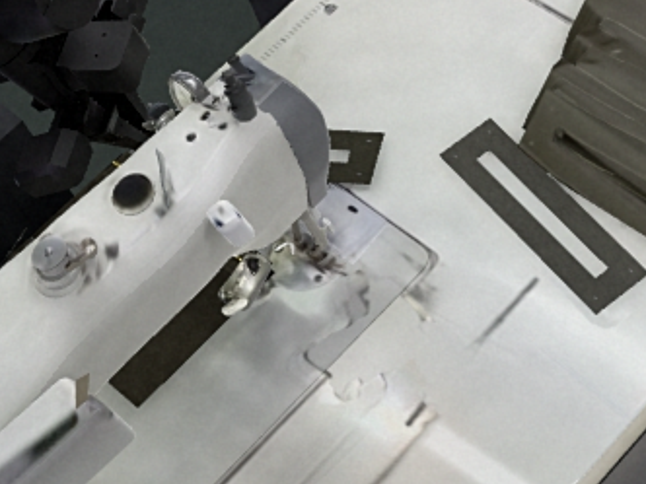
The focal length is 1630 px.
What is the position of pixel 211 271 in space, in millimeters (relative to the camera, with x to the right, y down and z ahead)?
(-78, 20, 1162)

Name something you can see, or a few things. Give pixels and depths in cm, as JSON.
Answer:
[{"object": "olive slotted strip", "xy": [358, 158], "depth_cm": 136.9}]

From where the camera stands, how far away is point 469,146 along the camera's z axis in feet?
4.435

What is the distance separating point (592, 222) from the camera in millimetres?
1287

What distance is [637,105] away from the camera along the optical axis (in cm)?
129.5

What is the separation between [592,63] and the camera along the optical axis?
1.321 m

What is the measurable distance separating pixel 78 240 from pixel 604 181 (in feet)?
1.393

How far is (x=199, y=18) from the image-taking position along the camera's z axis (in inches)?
96.76

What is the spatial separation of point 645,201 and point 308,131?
284 millimetres

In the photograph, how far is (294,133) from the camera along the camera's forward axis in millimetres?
1166

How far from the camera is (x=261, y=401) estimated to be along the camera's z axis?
127.7 centimetres

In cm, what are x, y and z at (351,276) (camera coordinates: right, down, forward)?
(2.3, 2.8, 131.6)

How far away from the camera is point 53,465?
106.5 cm
